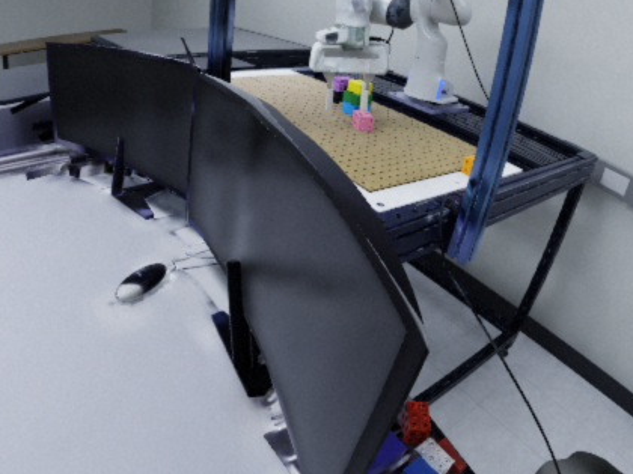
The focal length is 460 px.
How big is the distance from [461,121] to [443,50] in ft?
0.83

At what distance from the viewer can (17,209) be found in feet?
3.61

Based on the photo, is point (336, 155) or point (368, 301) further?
point (336, 155)

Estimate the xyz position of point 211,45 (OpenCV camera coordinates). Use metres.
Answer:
(-0.240, -0.450, 0.983)

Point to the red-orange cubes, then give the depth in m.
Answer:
(413, 426), 0.671 m

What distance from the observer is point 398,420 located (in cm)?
71.8

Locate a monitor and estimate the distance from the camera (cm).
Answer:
(359, 334), 36.4 cm

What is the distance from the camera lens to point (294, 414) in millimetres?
534

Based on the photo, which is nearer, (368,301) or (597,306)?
(368,301)

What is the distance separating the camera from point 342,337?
15.66 inches

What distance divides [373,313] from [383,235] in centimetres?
7.3

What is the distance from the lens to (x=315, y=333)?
467 millimetres

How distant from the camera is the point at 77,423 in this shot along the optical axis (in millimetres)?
612

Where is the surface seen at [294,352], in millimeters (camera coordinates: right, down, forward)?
(-25, 139, 534)

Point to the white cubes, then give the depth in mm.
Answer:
(437, 458), 619 mm

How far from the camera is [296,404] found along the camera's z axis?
1.736 ft

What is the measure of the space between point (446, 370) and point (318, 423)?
5.012ft

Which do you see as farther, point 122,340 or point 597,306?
point 597,306

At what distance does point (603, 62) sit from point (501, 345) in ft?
4.01

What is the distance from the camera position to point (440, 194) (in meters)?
0.91

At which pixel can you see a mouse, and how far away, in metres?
(151, 277), 0.906 metres
